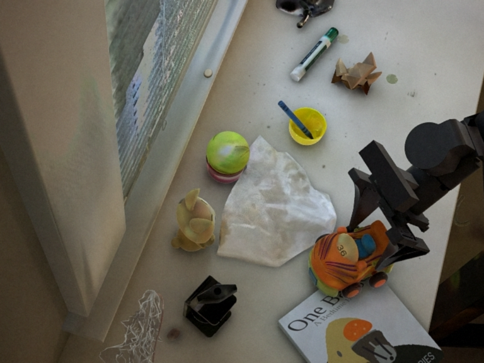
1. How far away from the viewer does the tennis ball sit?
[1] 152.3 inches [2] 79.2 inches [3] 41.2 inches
3
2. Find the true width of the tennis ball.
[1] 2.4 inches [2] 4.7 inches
1
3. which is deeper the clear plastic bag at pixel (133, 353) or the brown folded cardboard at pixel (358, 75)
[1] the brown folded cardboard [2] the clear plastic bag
1
